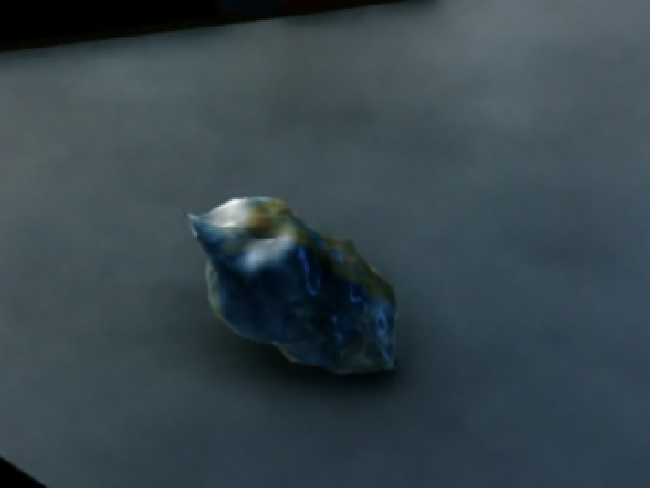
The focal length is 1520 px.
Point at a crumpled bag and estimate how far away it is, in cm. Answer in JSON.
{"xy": [291, 298], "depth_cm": 41.6}
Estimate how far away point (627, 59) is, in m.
0.639
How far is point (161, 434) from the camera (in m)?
0.412
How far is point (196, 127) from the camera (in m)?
0.571
